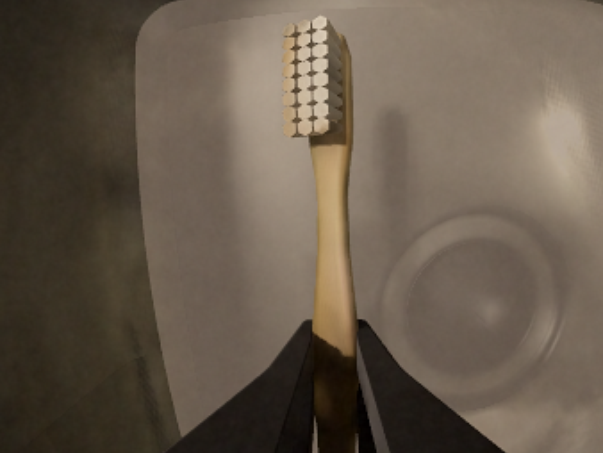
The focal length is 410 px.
- viewer distance to the wooden toothbrush at 311,66: 8.6 cm.
- d(the wooden toothbrush at 311,66, point 99,18): 10.6 cm.
- farthest of point 316,57 and point 106,120: Point 106,120.
- closest between point 99,18 and point 20,268: Point 20,268.
- camera-to-point 134,170 distance: 15.1 cm.
